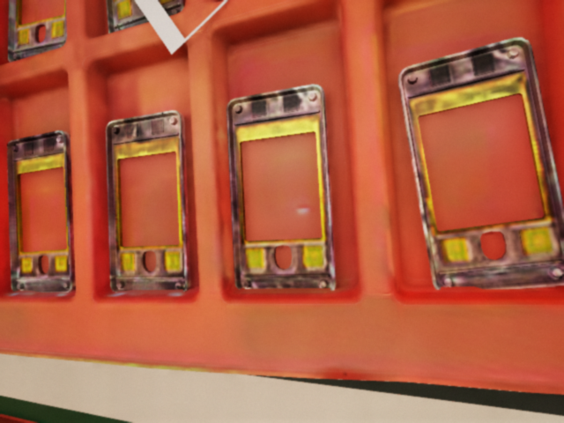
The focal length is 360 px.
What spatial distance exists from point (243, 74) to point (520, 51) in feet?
0.389

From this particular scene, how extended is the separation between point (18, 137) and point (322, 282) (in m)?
0.212

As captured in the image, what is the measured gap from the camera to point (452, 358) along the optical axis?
0.134 meters

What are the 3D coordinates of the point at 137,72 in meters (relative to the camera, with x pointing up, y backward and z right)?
(0.077, -0.199, -0.080)

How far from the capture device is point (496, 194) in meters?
0.143

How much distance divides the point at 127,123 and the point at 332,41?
4.62 inches

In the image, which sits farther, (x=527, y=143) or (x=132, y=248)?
(x=132, y=248)

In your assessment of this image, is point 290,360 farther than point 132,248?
No

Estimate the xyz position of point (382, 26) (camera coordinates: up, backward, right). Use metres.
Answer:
(0.080, -0.155, 0.044)

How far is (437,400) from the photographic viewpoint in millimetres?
186

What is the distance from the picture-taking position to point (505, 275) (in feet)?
0.456

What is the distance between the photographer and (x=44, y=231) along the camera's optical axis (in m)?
0.219

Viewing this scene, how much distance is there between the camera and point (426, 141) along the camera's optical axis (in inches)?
5.96

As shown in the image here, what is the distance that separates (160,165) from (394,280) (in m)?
0.132

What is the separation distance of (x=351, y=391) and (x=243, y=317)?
0.086m

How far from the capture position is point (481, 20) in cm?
14.5

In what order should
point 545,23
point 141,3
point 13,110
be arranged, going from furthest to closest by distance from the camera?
point 13,110
point 141,3
point 545,23

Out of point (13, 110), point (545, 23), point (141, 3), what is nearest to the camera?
point (545, 23)

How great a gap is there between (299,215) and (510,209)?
0.087 metres

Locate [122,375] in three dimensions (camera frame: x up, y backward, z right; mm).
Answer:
(-114, -249, -110)

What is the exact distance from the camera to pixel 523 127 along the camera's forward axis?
0.460ft

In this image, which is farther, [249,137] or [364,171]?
[249,137]

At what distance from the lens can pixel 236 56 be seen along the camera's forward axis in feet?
0.591
